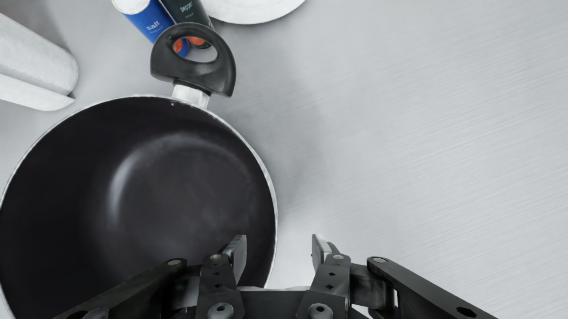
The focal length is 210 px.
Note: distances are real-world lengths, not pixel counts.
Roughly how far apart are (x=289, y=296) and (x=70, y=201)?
294 mm

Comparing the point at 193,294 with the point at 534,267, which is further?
the point at 534,267

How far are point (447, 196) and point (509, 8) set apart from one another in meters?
0.299

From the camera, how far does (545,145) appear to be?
0.965 ft

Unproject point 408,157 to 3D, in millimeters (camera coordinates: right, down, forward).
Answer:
(175, -3, 291)

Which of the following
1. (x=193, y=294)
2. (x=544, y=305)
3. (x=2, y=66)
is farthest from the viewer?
(x=544, y=305)

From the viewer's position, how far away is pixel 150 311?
79 mm

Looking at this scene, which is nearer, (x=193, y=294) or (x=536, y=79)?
(x=193, y=294)

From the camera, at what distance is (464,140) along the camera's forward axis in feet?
0.963

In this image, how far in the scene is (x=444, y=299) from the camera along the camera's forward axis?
2.69 inches

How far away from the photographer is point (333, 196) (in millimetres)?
286

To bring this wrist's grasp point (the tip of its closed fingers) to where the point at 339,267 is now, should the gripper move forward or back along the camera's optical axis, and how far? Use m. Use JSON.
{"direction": "back", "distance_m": 0.068}

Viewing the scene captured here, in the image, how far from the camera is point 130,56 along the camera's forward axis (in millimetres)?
297

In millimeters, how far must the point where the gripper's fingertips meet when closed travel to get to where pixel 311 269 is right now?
158

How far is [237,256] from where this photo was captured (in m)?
0.122

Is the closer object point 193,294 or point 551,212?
point 193,294

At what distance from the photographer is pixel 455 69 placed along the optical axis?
300 mm

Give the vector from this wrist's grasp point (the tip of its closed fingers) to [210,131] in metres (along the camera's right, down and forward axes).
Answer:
(-0.093, -0.101, 0.120)

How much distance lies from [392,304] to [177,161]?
0.281 m

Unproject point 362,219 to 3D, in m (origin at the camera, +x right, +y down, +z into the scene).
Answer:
(0.108, 0.083, 0.284)

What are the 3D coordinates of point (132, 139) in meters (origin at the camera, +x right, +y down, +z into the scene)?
(-0.193, -0.026, 0.262)

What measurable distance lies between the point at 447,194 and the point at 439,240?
6.5 centimetres

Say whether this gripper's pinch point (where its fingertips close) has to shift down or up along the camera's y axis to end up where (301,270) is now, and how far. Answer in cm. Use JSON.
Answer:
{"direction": "down", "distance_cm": 8.6}

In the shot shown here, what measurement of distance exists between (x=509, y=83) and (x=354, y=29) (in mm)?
238

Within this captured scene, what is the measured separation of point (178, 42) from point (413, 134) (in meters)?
0.344

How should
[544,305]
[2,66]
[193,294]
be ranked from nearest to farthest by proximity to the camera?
1. [193,294]
2. [2,66]
3. [544,305]

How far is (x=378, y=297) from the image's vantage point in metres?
0.093
